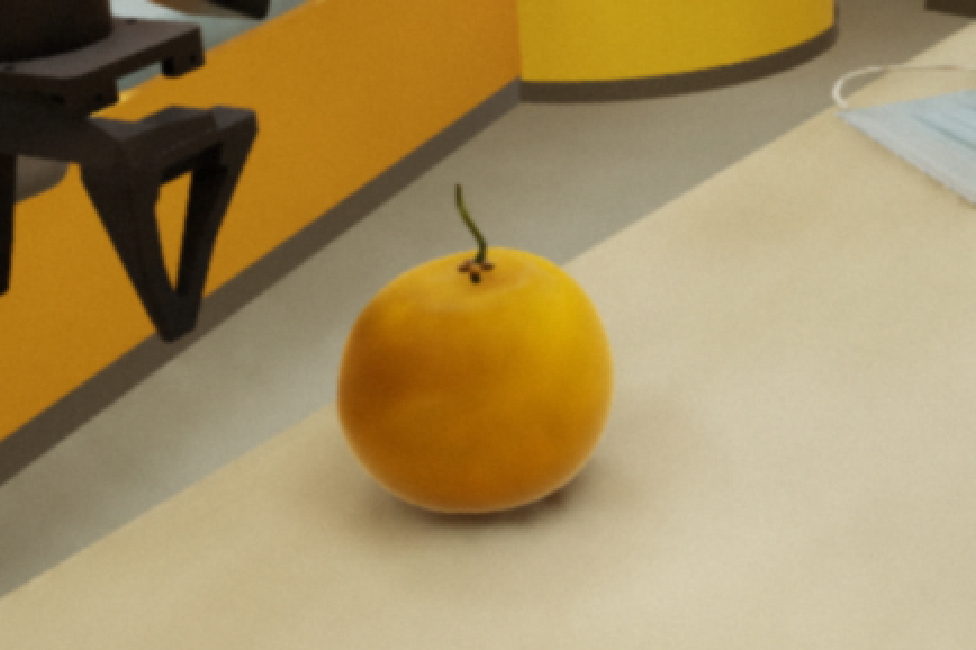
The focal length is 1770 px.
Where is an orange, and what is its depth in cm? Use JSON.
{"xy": [448, 345], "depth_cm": 45.1}
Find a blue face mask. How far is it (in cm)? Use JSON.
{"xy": [916, 122], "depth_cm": 74.7}
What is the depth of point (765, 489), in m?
0.476
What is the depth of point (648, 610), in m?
0.427
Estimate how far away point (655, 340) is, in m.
0.575
